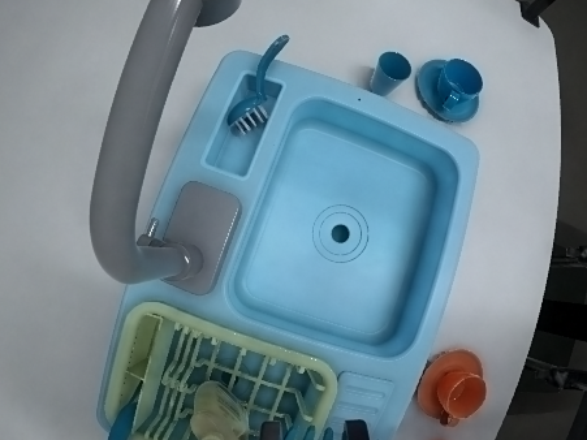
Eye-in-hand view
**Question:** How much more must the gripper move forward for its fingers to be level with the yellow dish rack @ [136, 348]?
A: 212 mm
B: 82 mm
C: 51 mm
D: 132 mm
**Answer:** D

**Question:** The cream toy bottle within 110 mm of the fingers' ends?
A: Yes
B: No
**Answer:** B

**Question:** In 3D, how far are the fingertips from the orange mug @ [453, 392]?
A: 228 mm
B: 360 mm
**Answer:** B

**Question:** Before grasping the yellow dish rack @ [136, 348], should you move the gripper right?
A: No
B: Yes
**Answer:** A

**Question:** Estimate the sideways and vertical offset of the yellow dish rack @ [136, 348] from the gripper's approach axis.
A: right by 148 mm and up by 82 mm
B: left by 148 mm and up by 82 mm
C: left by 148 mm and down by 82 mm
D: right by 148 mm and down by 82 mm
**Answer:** C

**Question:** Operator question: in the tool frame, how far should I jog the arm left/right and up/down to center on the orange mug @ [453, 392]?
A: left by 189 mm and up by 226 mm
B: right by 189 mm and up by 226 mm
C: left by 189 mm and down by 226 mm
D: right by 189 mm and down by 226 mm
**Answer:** D

